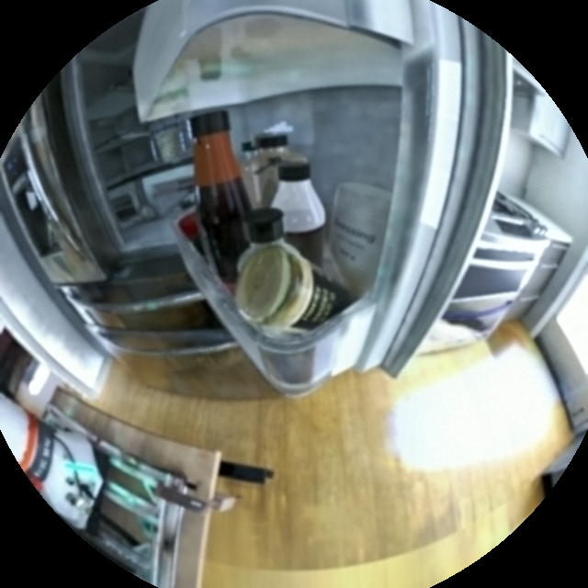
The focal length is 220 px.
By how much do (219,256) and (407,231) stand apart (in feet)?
0.549

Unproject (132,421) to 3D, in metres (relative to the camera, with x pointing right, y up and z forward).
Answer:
(-0.969, -0.765, 0.938)

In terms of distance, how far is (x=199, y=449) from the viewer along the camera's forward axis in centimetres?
32.1

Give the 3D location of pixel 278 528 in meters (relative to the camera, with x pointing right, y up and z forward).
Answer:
(-0.067, -1.033, 0.587)

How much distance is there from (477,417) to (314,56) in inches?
61.04

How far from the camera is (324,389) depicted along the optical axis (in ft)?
3.661

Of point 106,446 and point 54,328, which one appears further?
point 54,328

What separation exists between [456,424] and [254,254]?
4.480ft

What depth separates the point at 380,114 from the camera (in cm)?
17.4

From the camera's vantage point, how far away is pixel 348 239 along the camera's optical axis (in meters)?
0.208

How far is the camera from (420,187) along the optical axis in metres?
0.099

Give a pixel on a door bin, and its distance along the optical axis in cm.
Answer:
[305,367], 17.2 cm

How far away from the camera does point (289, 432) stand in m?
0.953

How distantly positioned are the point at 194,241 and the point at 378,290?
0.771 ft

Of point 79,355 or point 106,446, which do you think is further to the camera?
point 79,355

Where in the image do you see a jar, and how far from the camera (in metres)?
[303, 304], 0.145 metres

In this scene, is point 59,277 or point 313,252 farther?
point 59,277

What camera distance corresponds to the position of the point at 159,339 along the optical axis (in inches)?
27.66

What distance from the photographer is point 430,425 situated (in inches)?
34.59
